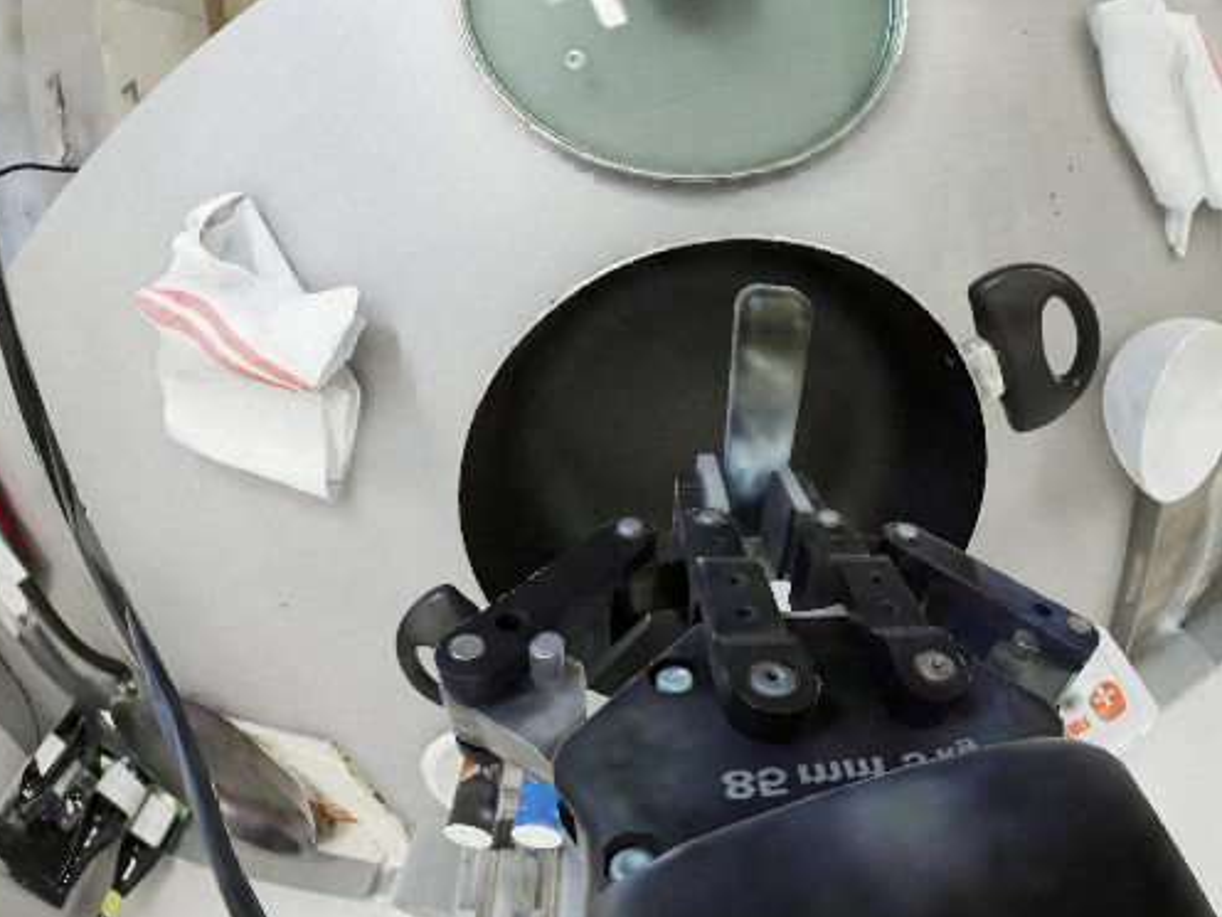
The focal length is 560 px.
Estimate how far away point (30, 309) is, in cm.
28.5
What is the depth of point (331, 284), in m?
0.294
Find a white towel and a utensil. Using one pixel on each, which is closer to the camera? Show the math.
White towel: at (1166, 85), depth ~ 20.8 cm
Utensil: at (760, 415), depth ~ 14.7 cm
Depths: 14.7 < 20.8
Answer: utensil
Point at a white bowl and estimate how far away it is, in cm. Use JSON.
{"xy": [1166, 400], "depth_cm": 30.3}
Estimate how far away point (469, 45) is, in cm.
23.4
